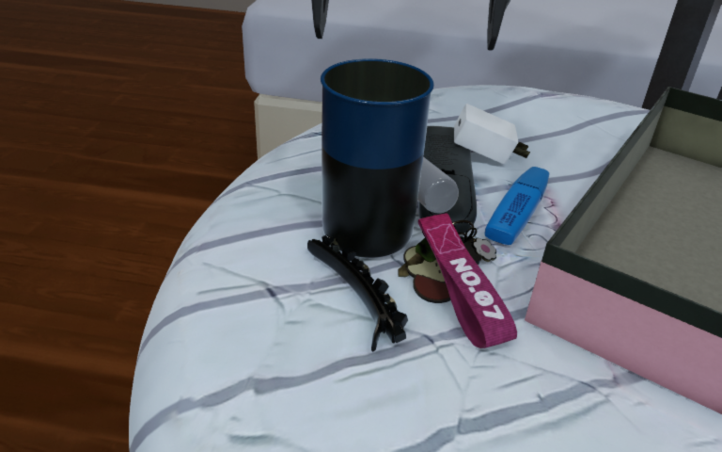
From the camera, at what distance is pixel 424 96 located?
0.350m

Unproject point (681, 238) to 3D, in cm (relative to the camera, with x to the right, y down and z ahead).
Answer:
(23.2, 0.9, 44.2)

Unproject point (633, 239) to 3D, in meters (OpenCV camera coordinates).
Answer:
(0.196, 0.010, 0.438)

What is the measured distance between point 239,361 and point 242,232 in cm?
12.0

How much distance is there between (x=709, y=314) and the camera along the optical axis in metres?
0.297

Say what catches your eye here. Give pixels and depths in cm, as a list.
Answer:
- black hair clip (321, 250): 39.7 cm
- blue marker pen (521, 200): 45.2 cm
- cup (353, 178): 37.0 cm
- white phone charger (478, 138): 50.8 cm
- pink lanyard (449, 278): 37.1 cm

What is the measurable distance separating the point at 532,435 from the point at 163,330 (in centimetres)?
21.0

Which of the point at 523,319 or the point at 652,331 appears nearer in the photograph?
the point at 652,331

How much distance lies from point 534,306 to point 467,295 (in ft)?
0.135

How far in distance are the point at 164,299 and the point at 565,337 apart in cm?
24.3

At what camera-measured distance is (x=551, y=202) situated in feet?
1.580

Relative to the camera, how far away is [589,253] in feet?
1.386

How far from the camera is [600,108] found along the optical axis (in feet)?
2.016

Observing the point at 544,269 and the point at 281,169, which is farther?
the point at 281,169

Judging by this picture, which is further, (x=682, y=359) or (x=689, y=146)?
(x=689, y=146)

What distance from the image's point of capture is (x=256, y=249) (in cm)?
41.0

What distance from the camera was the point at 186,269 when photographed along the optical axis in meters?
0.396

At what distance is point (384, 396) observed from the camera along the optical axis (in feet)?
1.032
